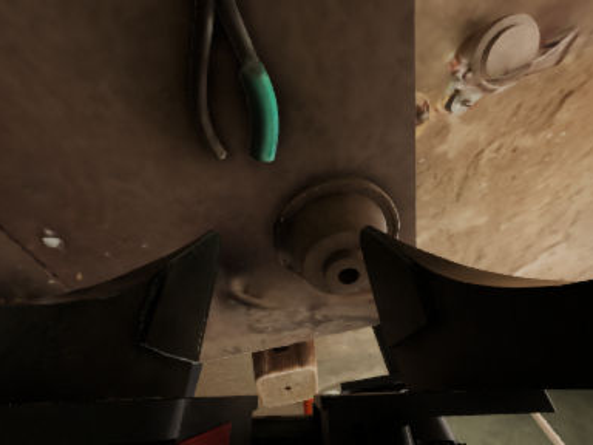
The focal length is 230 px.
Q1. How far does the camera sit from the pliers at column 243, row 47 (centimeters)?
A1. 13.5

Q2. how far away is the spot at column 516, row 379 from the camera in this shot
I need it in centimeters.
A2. 4.8

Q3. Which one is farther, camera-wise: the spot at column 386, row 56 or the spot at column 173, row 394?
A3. spot at column 386, row 56

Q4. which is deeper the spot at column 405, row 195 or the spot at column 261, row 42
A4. spot at column 405, row 195

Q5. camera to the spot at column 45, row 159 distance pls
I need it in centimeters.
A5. 17.1

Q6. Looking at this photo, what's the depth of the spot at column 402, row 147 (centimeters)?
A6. 18.1

